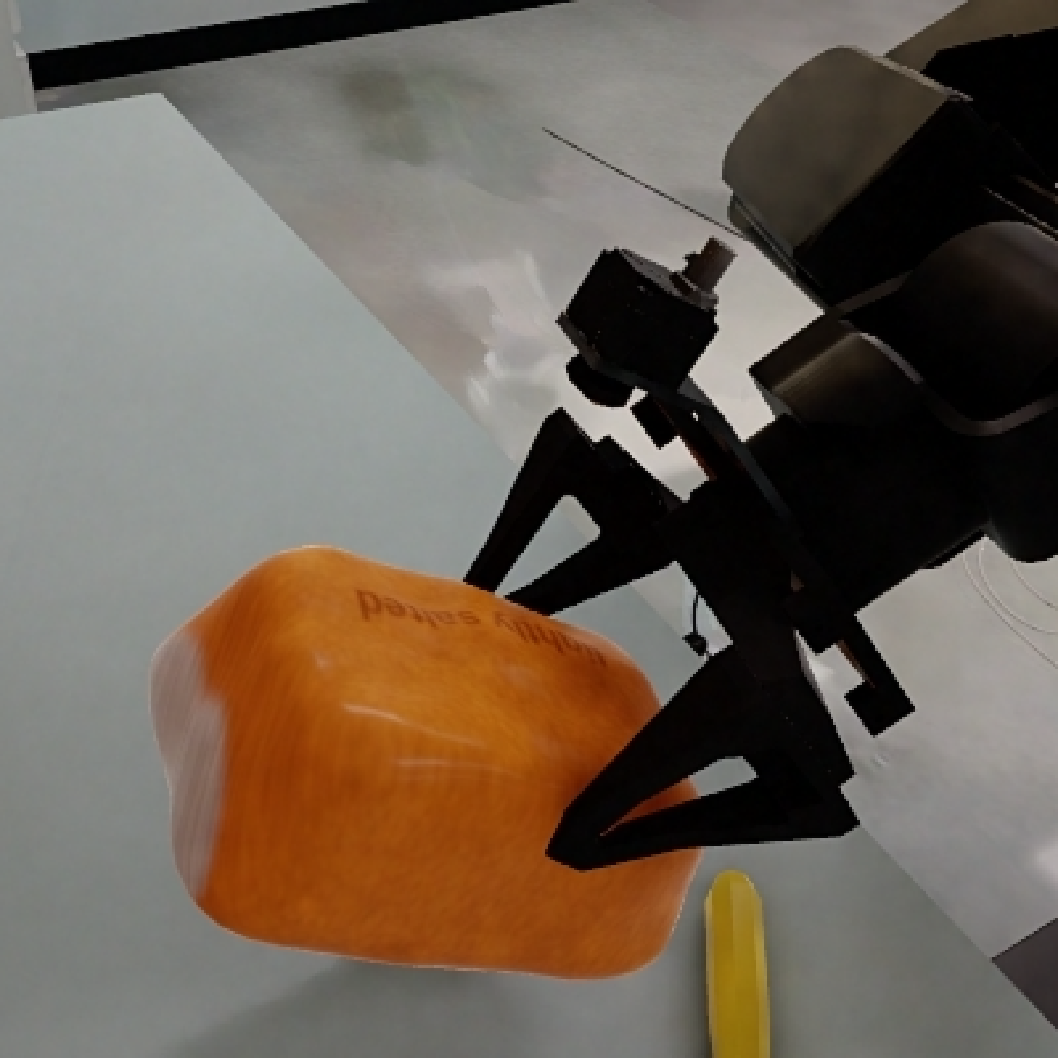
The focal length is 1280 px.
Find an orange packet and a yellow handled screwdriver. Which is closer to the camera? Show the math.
Orange packet: at (400, 768), depth ≈ 30.7 cm
Yellow handled screwdriver: at (733, 908), depth ≈ 44.2 cm
Depths: 30.7 < 44.2
Closer: orange packet
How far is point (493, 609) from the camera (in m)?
0.381
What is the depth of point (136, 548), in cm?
59.9
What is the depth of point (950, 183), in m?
0.472
